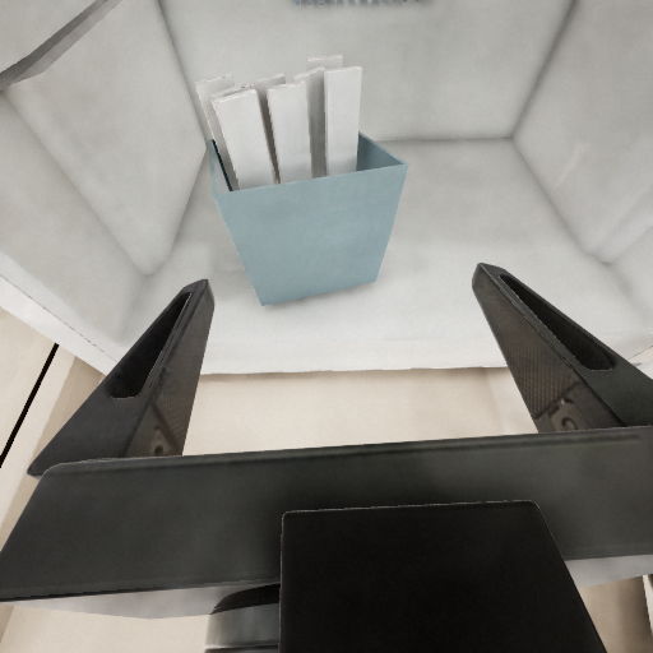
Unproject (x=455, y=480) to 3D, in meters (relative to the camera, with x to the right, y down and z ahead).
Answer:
(0.019, 0.023, 0.046)

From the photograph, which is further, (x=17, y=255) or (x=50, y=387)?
(x=50, y=387)

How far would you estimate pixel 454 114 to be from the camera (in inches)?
10.84

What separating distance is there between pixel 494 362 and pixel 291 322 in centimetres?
13.8

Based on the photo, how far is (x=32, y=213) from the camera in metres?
0.13

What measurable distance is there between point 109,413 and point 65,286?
0.11 meters

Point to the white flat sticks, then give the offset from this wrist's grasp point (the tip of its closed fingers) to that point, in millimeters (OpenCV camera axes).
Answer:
(272, 116), offset (-29, -74, 17)

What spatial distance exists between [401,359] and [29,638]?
0.24 metres

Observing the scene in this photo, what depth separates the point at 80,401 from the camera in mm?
216

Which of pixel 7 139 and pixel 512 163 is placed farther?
pixel 512 163

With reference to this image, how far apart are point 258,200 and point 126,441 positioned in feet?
0.32

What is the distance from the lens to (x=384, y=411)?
0.22 m

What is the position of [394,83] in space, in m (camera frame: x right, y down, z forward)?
(0.055, -0.196, 0.255)

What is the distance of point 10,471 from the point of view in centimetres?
17.6

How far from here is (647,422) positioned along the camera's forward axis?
0.206 feet

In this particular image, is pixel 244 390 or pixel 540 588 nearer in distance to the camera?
pixel 540 588

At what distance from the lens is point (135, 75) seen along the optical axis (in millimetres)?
187

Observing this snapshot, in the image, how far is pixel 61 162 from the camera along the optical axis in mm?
145
